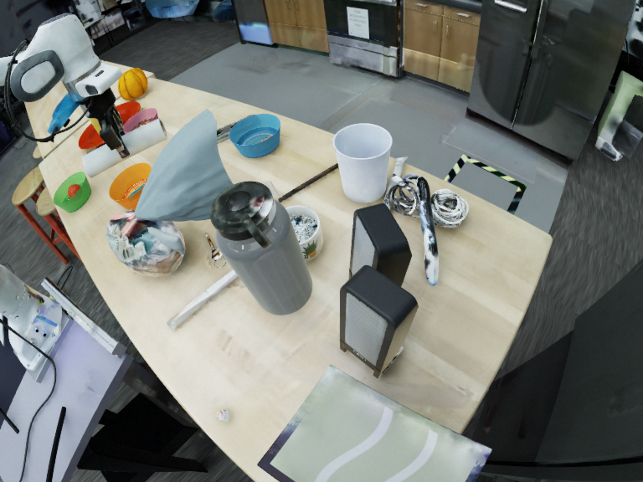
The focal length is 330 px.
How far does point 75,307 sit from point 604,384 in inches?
47.14

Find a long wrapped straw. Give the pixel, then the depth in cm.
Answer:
(217, 285), 51.8 cm

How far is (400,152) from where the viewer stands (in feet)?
6.91

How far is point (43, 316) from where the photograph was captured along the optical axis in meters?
0.64

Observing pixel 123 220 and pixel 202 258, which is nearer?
pixel 123 220

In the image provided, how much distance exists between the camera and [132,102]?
98.2 centimetres

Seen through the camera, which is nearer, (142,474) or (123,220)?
(123,220)

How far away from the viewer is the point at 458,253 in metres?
0.51

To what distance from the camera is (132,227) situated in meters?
0.48

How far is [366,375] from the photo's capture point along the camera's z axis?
42.1cm

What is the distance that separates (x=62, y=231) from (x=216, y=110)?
48.47 inches

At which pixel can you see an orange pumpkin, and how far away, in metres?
(131, 82), 0.979 metres

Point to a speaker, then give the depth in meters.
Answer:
(389,319), 0.291 meters

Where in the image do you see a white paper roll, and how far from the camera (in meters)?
(101, 162), 0.616 meters

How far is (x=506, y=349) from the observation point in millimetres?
408

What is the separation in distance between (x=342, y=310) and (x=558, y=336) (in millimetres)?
1519

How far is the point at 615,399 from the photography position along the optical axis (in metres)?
0.35

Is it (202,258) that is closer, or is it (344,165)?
(344,165)

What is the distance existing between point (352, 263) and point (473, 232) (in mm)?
238

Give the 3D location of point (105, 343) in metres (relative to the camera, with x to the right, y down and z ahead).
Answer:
(-0.497, 0.237, 0.629)

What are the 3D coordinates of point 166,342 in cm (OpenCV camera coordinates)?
(-25.1, 16.5, 48.0)
